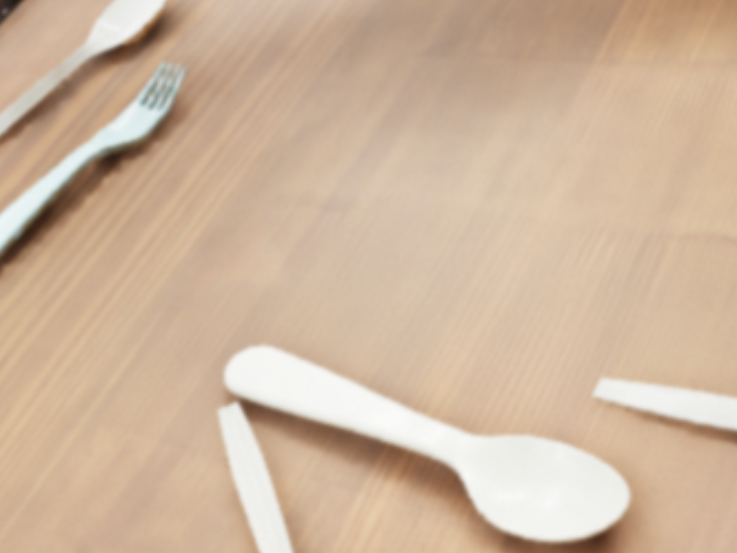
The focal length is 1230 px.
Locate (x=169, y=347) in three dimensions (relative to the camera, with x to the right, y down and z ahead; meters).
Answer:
(-0.074, 0.027, 0.456)

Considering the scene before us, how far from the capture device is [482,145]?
0.490 meters

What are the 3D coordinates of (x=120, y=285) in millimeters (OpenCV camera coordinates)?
(-99, 4, 492)

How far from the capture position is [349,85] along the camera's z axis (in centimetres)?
54.8

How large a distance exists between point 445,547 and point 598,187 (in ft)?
0.523

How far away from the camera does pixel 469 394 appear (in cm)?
39.6

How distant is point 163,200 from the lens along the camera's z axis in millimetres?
526

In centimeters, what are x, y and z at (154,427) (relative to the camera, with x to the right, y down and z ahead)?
(-7.5, 5.3, 42.7)

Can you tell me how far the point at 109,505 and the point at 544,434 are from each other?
0.483 ft

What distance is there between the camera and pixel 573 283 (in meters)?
0.420

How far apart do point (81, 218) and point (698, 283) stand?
267mm

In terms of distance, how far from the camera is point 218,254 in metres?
0.488

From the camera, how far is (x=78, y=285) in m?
0.500

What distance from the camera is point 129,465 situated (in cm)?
41.7

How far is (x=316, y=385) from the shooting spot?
0.404 m
